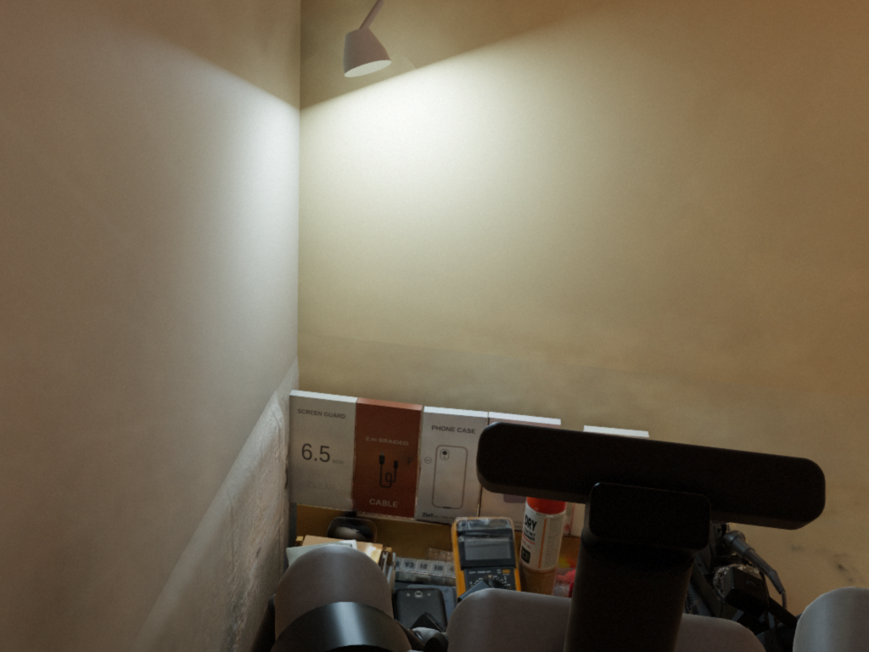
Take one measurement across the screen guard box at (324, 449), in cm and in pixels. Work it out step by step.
Physical span ≈ 9.9 cm
Endpoints: (288, 448), (354, 451)
Apparent span = √((354 − 288)² + (451 − 448)²) = 66 px
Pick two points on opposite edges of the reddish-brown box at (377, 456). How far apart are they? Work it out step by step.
Physical span ≈ 9.4 cm
Endpoints: (354, 455), (418, 460)
Apparent span = √((418 − 354)² + (460 − 455)²) = 64 px
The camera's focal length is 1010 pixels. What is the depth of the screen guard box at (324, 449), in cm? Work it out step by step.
Distance from the camera = focal length × physical span / apparent span = 1010 × 9.9 / 66 = 151.5 cm
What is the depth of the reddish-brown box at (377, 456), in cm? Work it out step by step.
Distance from the camera = focal length × physical span / apparent span = 1010 × 9.4 / 64 = 148.3 cm
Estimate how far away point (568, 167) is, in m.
1.324
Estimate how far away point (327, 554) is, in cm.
70.4
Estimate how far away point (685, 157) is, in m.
1.299
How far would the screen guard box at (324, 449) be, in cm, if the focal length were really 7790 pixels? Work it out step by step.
Distance from the camera = focal length × physical span / apparent span = 7790 × 9.9 / 66 = 1168.5 cm
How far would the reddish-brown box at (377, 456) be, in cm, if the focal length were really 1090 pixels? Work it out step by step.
Distance from the camera = focal length × physical span / apparent span = 1090 × 9.4 / 64 = 160.1 cm
